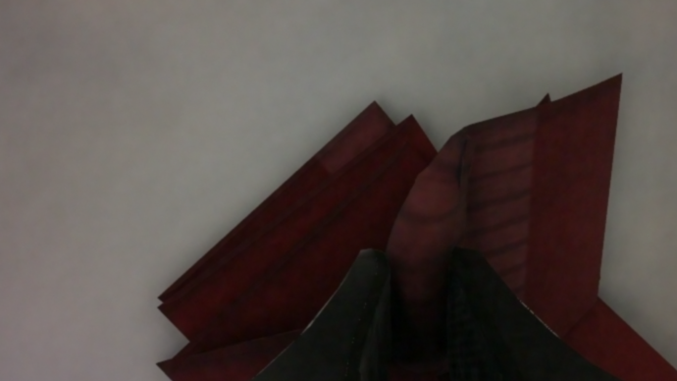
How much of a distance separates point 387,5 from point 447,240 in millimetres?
81

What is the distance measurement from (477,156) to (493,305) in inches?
1.75

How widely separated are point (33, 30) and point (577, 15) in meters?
0.156

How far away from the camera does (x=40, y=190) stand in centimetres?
15.5

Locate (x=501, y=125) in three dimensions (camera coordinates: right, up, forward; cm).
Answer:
(3.7, 1.5, 12.7)

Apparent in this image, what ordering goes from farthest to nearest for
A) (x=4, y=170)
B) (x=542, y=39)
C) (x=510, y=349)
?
1. (x=542, y=39)
2. (x=4, y=170)
3. (x=510, y=349)

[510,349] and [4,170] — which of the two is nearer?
[510,349]

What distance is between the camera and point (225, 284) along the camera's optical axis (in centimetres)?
16.3

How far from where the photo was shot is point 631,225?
0.653 ft

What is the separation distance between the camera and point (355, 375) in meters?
0.076

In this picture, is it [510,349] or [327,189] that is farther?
[327,189]

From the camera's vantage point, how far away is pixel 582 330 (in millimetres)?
180

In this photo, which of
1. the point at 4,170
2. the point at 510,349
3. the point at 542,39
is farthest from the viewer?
the point at 542,39

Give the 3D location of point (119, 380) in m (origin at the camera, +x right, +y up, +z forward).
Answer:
(-0.063, -0.054, 0.172)

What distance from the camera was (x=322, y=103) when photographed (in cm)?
16.5

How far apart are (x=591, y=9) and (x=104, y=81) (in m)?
0.147

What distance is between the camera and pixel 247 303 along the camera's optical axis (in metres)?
0.161

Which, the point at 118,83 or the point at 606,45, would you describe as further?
the point at 606,45

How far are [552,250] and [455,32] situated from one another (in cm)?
7.0

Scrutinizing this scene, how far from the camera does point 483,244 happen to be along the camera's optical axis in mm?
137

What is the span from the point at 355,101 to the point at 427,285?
0.241 feet

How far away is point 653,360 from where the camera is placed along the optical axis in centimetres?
19.3

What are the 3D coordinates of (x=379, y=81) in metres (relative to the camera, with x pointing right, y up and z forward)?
(0.012, 0.032, 0.167)
